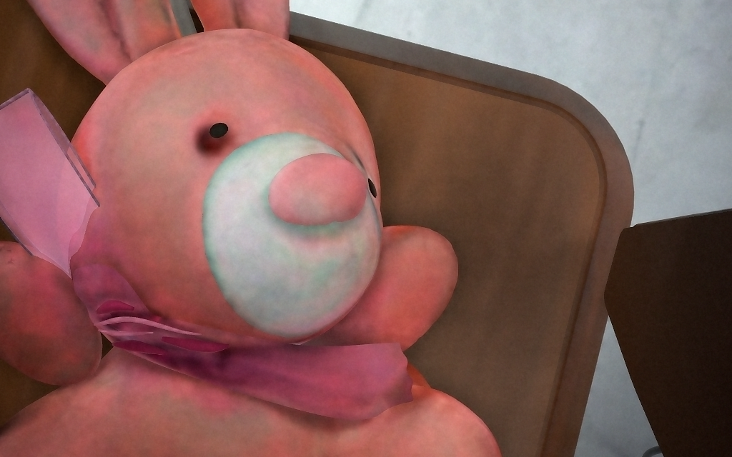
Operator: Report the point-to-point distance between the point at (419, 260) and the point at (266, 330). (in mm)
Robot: 17
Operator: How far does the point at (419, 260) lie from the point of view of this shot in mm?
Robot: 77
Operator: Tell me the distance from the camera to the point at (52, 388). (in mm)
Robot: 98
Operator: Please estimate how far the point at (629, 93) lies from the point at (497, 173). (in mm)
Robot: 825
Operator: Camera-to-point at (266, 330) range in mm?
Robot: 71
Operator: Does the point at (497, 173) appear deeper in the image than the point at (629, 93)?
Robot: no
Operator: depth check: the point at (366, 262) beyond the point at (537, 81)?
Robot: no
